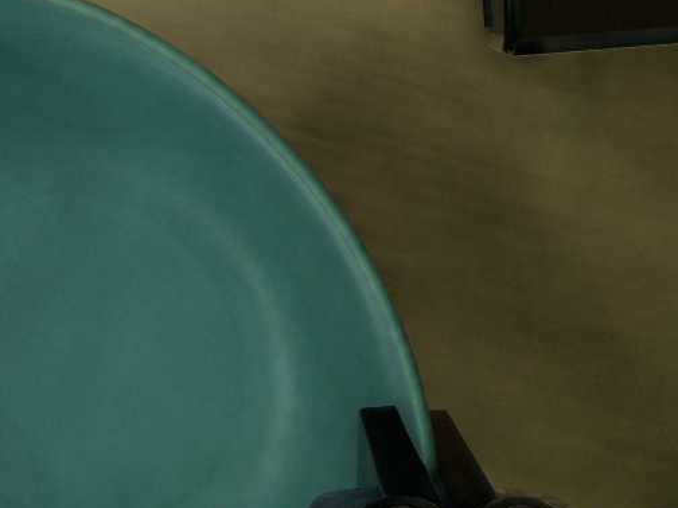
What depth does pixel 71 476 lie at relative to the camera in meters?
0.225

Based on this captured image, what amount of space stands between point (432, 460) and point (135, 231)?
3.78 inches

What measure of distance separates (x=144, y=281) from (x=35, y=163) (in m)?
0.037

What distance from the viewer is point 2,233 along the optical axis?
214 millimetres

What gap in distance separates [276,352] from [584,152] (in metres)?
0.109

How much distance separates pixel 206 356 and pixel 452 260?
0.294 ft

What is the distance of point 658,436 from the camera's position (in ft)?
0.931

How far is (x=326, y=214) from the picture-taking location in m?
0.141

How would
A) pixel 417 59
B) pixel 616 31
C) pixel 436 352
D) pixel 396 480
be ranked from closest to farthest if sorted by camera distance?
1. pixel 396 480
2. pixel 616 31
3. pixel 417 59
4. pixel 436 352

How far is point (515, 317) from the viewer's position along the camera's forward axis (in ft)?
0.912

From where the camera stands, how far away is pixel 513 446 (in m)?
0.288

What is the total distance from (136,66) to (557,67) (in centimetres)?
13.1

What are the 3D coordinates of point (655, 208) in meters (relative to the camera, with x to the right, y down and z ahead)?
(0.087, -0.013, 0.268)

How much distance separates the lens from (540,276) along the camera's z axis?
0.901 ft

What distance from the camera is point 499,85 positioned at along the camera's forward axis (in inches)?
10.32

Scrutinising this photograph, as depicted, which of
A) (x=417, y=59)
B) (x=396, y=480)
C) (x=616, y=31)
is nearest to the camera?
(x=396, y=480)

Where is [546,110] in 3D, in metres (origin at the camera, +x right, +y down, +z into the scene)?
(0.057, -0.039, 0.263)

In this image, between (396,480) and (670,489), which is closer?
(396,480)

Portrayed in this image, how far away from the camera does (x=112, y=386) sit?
219 mm

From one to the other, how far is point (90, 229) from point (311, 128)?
0.265 feet

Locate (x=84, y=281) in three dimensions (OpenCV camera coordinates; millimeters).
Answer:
(-59, 6, 215)

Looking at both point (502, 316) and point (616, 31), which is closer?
point (616, 31)

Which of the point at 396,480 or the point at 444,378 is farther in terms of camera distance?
the point at 444,378
